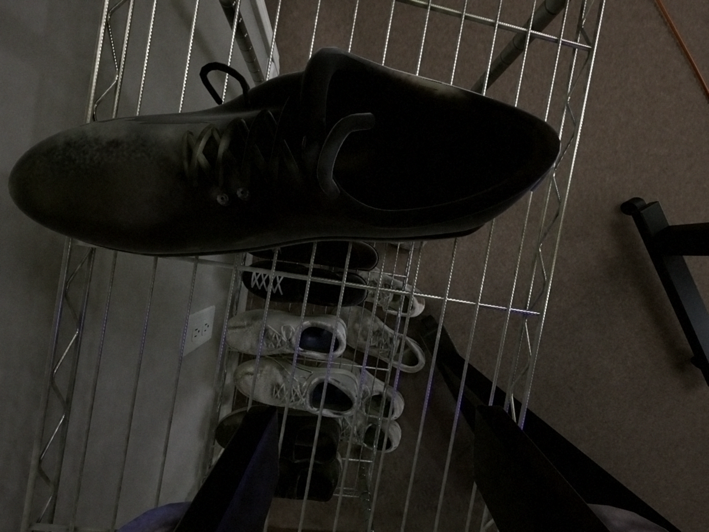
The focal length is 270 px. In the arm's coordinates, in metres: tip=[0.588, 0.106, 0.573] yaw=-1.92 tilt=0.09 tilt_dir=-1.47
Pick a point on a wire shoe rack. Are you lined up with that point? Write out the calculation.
Wire shoe rack: pixel (555, 6)
Going straight down, the gripper lands at: (337, 281)
Gap right in the picture ≈ 0.223 m
Gap up in the picture ≈ 0.314 m
Picture right, in the arm's axes = (cos(yaw), sin(yaw)) = (cos(-1.92), sin(-1.92)) = (-0.342, -0.940)
Picture up, in the arm's axes = (-sin(yaw), cos(yaw)) = (0.940, -0.342)
Move = gap right × picture right + gap up × picture up = 0.223 × (-0.342, -0.940) + 0.314 × (0.940, -0.342) = (0.219, -0.317) m
New position = tip + move = (0.588, 0.106) + (0.219, -0.317) = (0.807, -0.211) m
Length of the move = √(0.219² + (-0.317)²) = 0.385 m
Lined up (within 0.02 m)? 0.385 ≥ 0.02, so no
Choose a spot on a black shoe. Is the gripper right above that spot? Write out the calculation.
Black shoe: pixel (88, 181)
Going straight down, the gripper lands at: (337, 281)
Gap right in the picture ≈ -0.140 m
Gap up in the picture ≈ 0.093 m
Picture right, in the arm's axes = (cos(yaw), sin(yaw)) = (cos(-1.92), sin(-1.92)) = (-0.342, -0.940)
Picture up, in the arm's axes = (-sin(yaw), cos(yaw)) = (0.940, -0.342)
Move = gap right × picture right + gap up × picture up = -0.140 × (-0.342, -0.940) + 0.093 × (0.940, -0.342) = (0.135, 0.100) m
New position = tip + move = (0.588, 0.106) + (0.135, 0.100) = (0.723, 0.206) m
Length of the move = √(0.135² + 0.100²) = 0.168 m
Lined up (within 0.02 m)? 0.168 ≥ 0.02, so no
